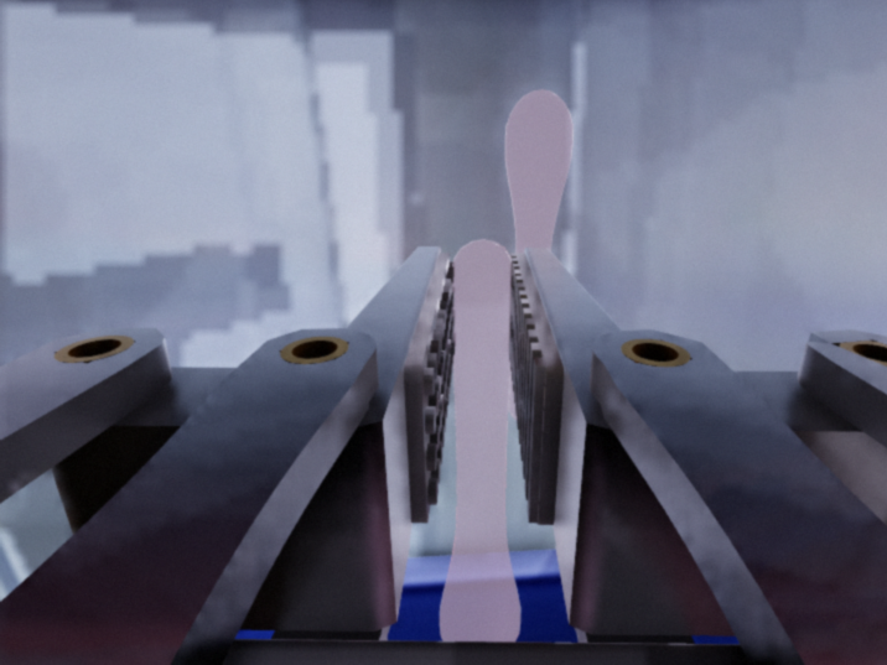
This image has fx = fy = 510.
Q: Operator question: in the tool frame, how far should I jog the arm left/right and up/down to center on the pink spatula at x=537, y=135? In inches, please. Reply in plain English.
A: Aligning the claw with the pink spatula at x=537, y=135 in gripper coordinates takes 0.7 in right and 1.3 in up.
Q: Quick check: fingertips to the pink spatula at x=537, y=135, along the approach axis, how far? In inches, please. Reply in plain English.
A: Only counting the approach direction, the pink spatula at x=537, y=135 is forward of the fingertip plane by 2.9 in.
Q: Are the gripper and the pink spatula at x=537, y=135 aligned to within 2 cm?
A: No.
